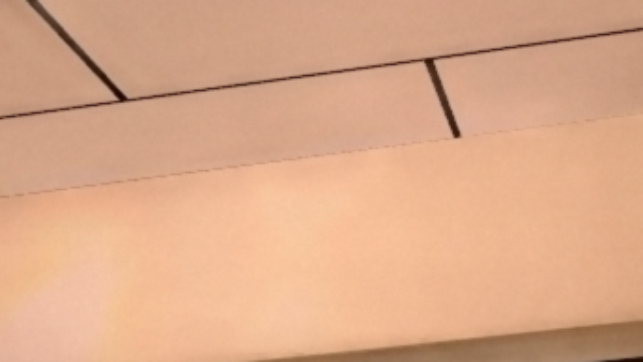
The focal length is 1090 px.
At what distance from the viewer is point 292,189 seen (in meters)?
0.204

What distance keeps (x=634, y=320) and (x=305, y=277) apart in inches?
2.30

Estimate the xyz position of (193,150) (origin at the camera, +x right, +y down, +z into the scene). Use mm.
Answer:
(-23, -6, 200)

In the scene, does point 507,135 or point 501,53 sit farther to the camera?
point 507,135

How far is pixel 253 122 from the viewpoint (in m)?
0.190

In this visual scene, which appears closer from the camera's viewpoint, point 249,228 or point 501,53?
point 501,53

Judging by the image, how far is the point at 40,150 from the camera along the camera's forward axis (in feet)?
0.648

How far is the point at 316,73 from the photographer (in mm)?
172

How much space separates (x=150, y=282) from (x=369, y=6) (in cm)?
7.7

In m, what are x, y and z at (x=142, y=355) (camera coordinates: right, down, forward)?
(-0.032, 0.032, 0.201)

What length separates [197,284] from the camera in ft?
0.665

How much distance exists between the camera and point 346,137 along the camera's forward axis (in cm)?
19.8

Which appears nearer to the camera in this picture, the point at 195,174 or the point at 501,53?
the point at 501,53

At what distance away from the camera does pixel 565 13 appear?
0.157m

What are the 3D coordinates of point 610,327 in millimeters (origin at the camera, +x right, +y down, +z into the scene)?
(48, 24, 178)

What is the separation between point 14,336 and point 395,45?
0.095m

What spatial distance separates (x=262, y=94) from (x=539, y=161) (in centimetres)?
5.2

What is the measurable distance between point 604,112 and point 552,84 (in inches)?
0.69

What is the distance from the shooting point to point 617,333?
0.177 m

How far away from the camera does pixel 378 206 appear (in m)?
0.199

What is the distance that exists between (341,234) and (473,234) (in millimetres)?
24
